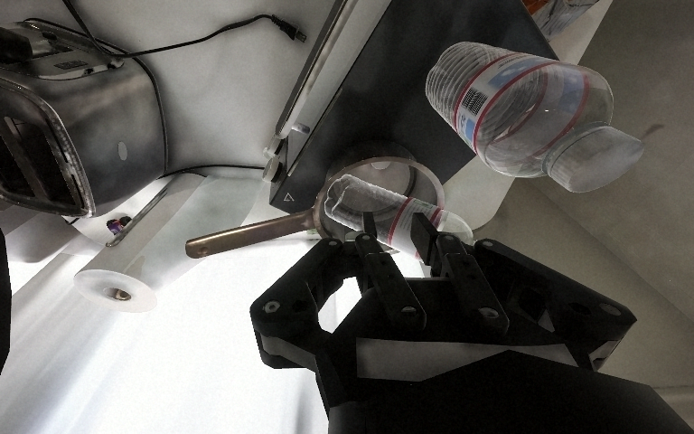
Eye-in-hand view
The black power cord seen at (x=289, y=26) lies at roughly 0.349 metres from the camera.
Judging by eye, the white paper towel roll seen at (x=149, y=276) is 0.356 metres from the camera.
The vector from the water bottle seen at (x=493, y=90) to the surface at (x=1, y=76) has a length of 0.487 metres.
The camera sees the paper towel holder seen at (x=107, y=245) at a depth of 0.349 metres.
Straight-line distance, the paper towel holder seen at (x=107, y=245) to the surface at (x=260, y=80): 0.368 metres.
